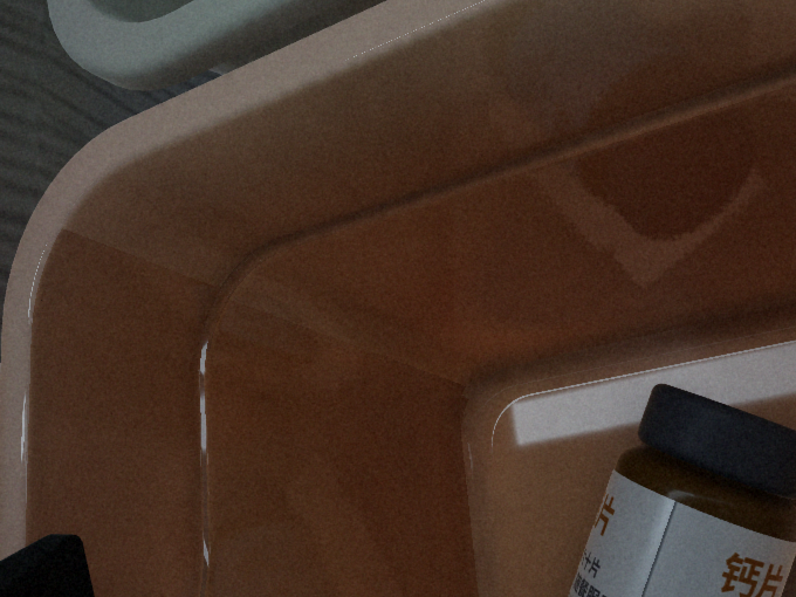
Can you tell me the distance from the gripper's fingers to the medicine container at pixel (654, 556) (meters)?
About 0.161 m.
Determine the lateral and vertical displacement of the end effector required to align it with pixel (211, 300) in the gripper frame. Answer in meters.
Left: 0.065 m, down: 0.041 m.
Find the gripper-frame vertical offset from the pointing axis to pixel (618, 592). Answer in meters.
Down: 0.111 m.
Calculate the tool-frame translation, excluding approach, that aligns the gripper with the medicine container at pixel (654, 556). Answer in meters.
Right: 0.050 m, down: 0.100 m.
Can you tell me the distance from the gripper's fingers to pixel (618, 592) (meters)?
About 0.165 m.
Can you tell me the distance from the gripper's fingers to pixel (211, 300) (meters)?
About 0.166 m.
